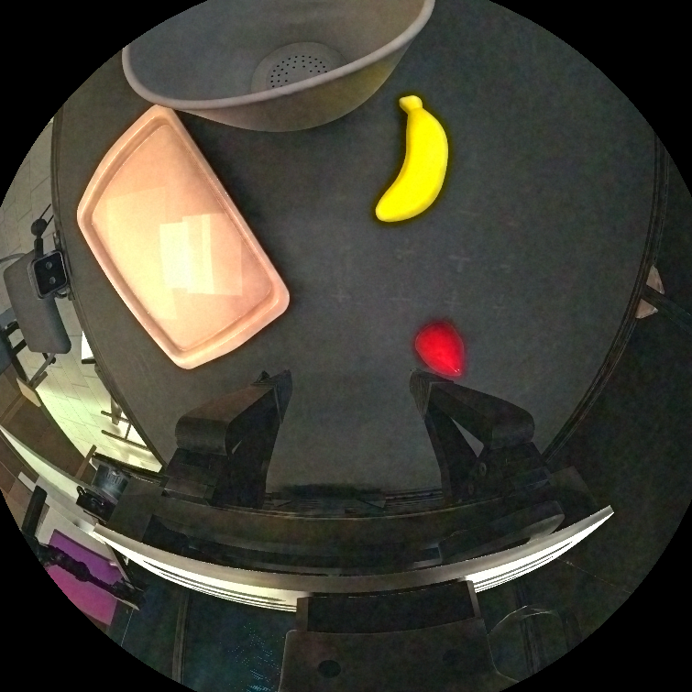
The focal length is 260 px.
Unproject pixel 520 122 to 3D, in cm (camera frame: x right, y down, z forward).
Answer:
(14.2, -18.4, 12.0)

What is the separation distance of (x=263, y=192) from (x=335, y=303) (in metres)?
0.106

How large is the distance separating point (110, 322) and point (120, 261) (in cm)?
8.3

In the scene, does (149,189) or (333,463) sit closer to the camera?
(149,189)

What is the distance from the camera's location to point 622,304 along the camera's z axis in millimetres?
207

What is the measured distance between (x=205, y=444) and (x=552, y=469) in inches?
23.69

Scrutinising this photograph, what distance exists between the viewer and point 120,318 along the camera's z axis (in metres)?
0.206

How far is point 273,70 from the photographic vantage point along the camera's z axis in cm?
10.1

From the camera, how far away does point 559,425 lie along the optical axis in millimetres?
333

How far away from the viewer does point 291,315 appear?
0.706ft

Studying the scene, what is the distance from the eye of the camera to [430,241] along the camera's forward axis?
18.3 centimetres

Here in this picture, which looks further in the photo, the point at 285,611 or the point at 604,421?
the point at 285,611

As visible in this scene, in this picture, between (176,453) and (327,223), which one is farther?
(327,223)

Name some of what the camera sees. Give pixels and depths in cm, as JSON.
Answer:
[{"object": "red rounded toy", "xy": [438, 347], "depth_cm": 20.0}, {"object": "pale pink tray", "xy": [127, 220], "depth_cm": 15.3}, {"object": "yellow banana", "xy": [422, 178], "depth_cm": 13.1}]

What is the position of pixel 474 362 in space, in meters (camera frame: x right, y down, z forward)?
(0.134, 0.017, 0.248)

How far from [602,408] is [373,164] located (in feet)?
1.594

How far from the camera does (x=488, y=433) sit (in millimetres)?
71

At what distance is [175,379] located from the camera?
252mm
